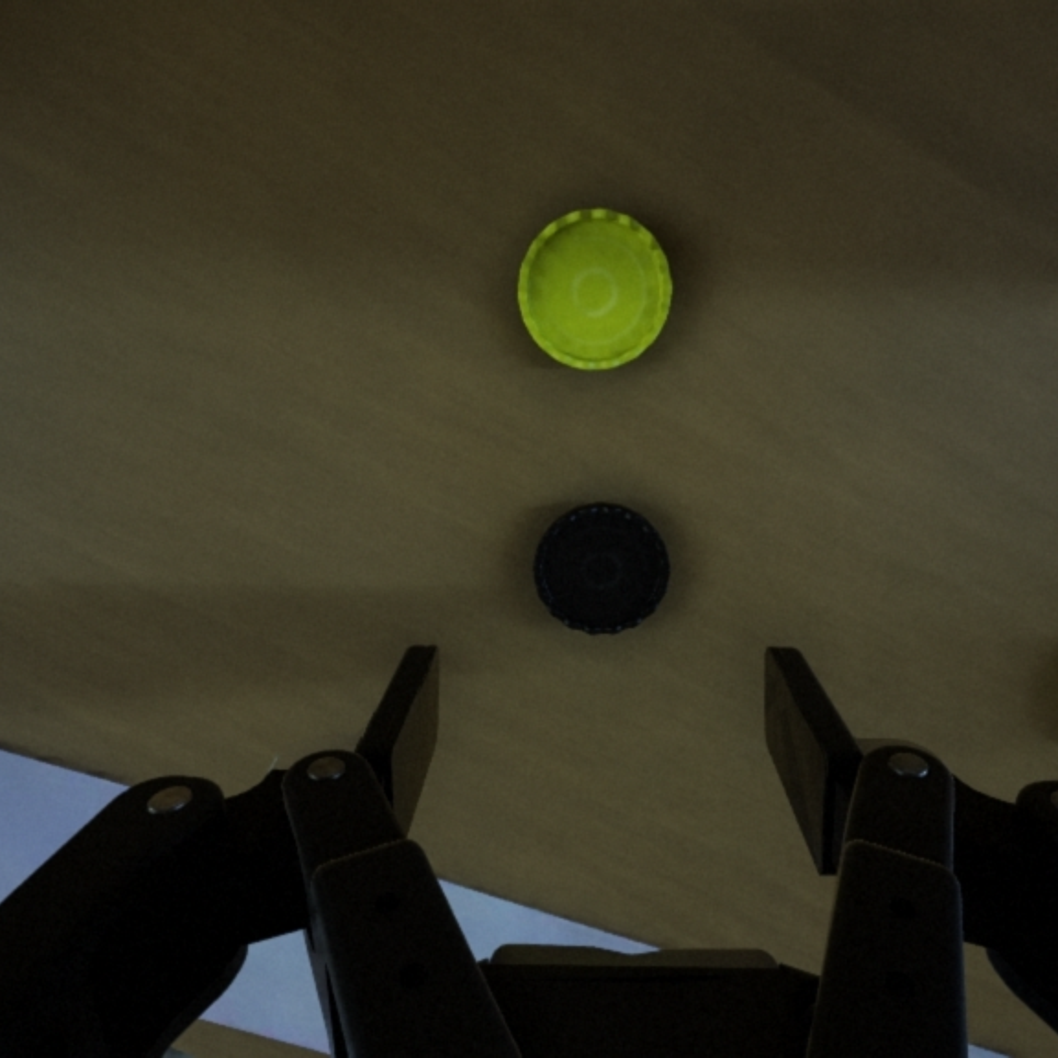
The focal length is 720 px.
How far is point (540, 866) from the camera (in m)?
0.20
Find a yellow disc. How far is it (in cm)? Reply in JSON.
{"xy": [579, 318], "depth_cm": 15.2}
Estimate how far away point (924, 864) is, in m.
0.08
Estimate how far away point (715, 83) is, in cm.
14.3
